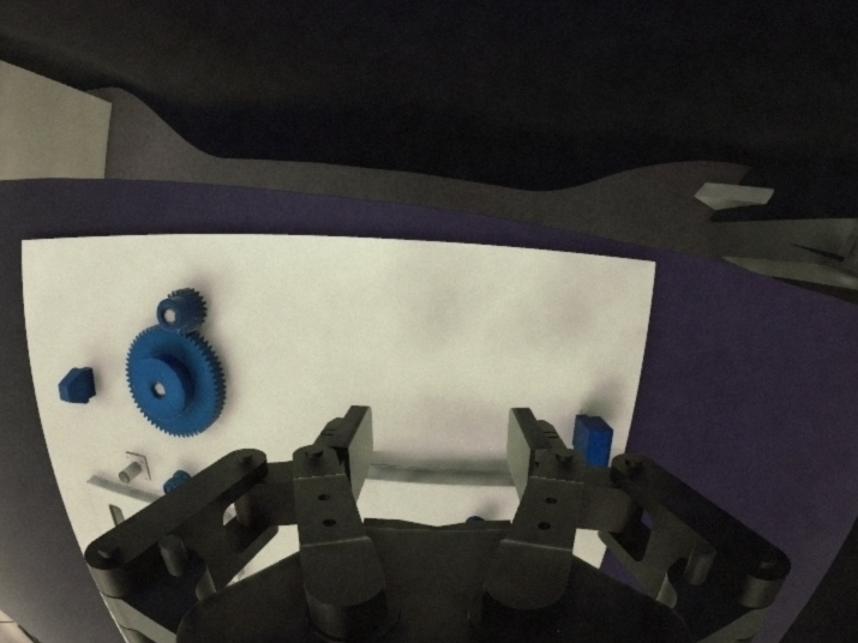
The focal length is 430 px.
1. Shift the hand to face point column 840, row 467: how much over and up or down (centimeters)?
right 32.1 cm; down 8.9 cm
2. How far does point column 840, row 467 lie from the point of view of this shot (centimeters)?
about 21.7 cm
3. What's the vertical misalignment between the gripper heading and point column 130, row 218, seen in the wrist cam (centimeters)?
up 8.9 cm
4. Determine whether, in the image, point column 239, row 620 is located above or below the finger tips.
below
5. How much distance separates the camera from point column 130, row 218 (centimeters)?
about 19.2 cm
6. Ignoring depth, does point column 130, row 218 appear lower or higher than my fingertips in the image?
higher
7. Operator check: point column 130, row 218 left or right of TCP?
left
